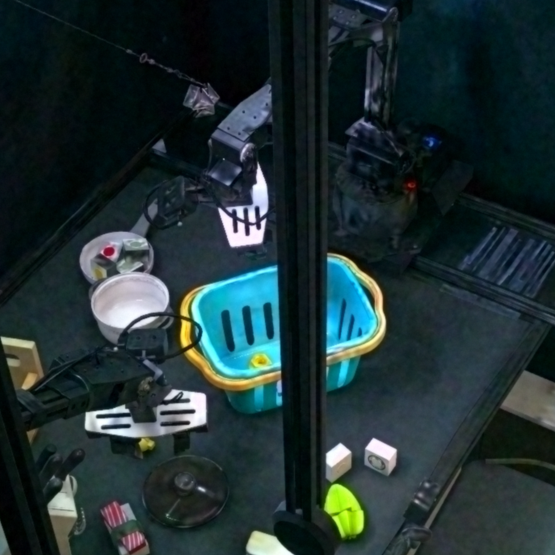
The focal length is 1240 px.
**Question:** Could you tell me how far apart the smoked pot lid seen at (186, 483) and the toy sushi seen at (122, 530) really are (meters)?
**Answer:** Roughly 0.11m.

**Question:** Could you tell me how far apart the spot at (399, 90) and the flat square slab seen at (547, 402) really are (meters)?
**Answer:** Roughly 0.57m.

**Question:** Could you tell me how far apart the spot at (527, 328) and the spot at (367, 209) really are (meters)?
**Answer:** Roughly 0.30m.

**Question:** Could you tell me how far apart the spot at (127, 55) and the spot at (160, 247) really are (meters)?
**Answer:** Roughly 0.32m.

